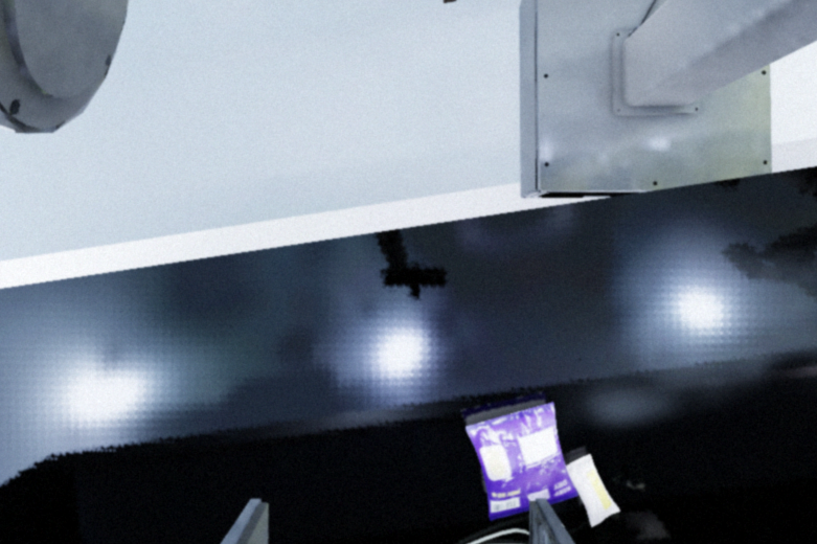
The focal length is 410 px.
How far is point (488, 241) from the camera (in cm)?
57.4
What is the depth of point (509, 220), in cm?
57.4
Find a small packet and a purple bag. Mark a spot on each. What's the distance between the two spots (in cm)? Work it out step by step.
Small packet: pixel (583, 483), depth ~ 54.3 cm
Purple bag: pixel (506, 450), depth ~ 53.1 cm
Gap in the image plane ~ 11.6 cm
Depth gap = 54.3 - 53.1 = 1.2 cm
Distance = sqrt(gap in the image plane**2 + depth gap**2) = sqrt(11.6**2 + 1.2**2) = 11.7 cm
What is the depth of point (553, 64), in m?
0.93
